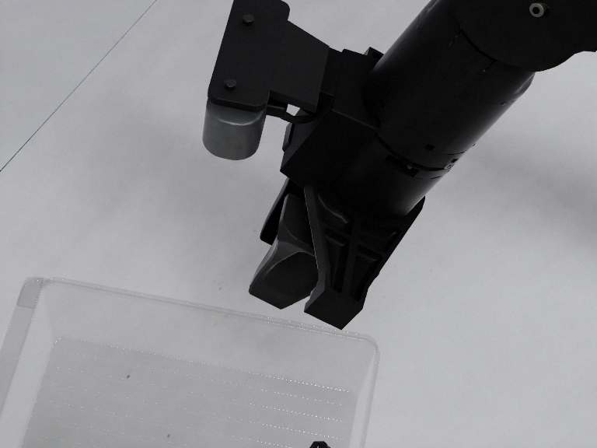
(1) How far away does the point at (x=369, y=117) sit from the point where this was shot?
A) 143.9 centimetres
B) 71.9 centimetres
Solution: B) 71.9 centimetres
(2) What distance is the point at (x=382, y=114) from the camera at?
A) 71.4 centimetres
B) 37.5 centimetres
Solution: A) 71.4 centimetres
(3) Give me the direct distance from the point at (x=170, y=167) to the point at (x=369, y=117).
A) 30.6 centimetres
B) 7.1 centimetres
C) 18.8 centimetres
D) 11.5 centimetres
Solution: A) 30.6 centimetres
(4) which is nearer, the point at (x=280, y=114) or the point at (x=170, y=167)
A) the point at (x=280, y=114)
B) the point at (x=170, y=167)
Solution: A) the point at (x=280, y=114)
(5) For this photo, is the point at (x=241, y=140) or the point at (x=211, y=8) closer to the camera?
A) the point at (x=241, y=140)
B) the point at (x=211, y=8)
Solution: A) the point at (x=241, y=140)
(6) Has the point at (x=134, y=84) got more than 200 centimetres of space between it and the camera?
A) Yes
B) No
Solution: B) No
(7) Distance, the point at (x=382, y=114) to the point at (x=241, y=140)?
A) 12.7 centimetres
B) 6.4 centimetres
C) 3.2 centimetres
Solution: B) 6.4 centimetres
